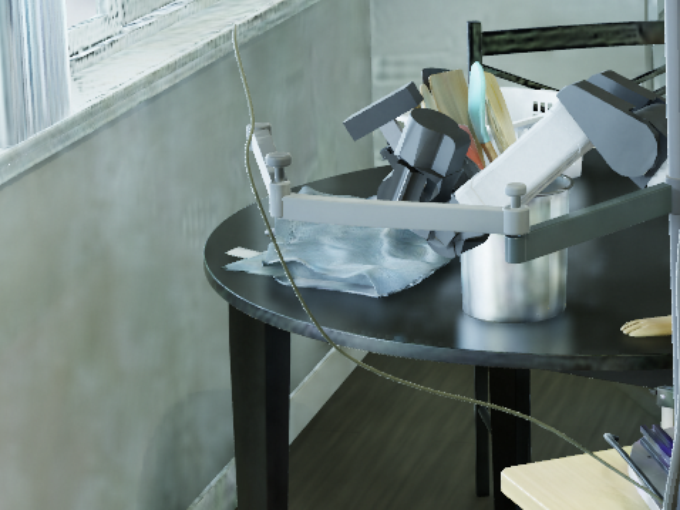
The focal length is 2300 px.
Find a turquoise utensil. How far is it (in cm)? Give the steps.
Location: (474, 86)
Endpoints: (472, 67), (486, 157)
Size in pixels = √((486 − 472)² + (157 − 67)²) = 91 px
Actual size ≈ 11.2 cm
Depth = focal length × actual size ÷ size in pixels = 2300 × 11.2 ÷ 91 = 283.1 cm
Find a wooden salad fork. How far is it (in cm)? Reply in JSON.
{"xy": [657, 324], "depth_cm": 268.2}
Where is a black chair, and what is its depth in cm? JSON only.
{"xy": [546, 34], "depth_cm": 407.4}
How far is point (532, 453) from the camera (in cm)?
445.4
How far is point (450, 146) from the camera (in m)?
2.484
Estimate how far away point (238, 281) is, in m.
2.950
